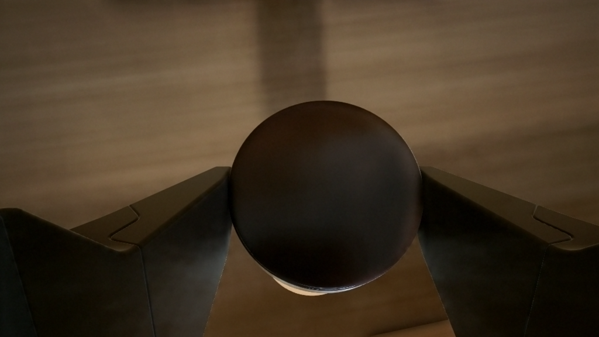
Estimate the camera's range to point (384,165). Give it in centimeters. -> 10.1 cm
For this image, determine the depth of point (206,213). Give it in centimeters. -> 8.5 cm
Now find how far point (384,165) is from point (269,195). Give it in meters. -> 0.027 m
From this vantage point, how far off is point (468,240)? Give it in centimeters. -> 7.9 cm
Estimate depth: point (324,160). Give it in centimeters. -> 10.2 cm
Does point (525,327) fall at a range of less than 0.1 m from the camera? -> yes
